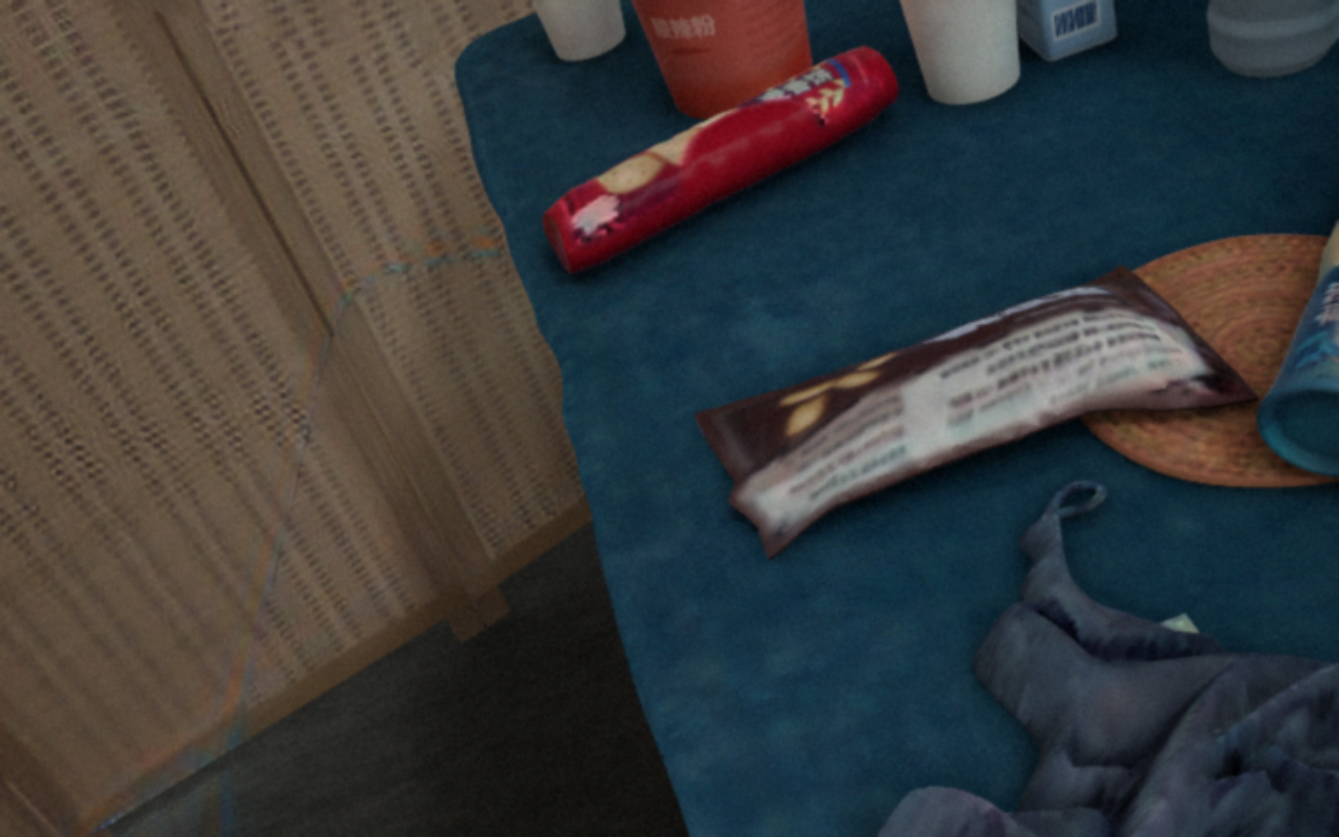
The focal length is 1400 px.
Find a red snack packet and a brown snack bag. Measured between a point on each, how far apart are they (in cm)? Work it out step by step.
Red snack packet: pixel (726, 140), depth ≈ 74.7 cm
Brown snack bag: pixel (971, 363), depth ≈ 55.7 cm
Offset across the image ≈ 15.5 cm
Depth offset = 74.7 - 55.7 = 19.0 cm
Total distance = sqrt(offset across the image^2 + depth offset^2) = sqrt(15.5^2 + 19.0^2) = 24.5 cm
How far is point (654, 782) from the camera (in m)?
1.432
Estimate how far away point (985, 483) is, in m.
0.548
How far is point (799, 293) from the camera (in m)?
0.683
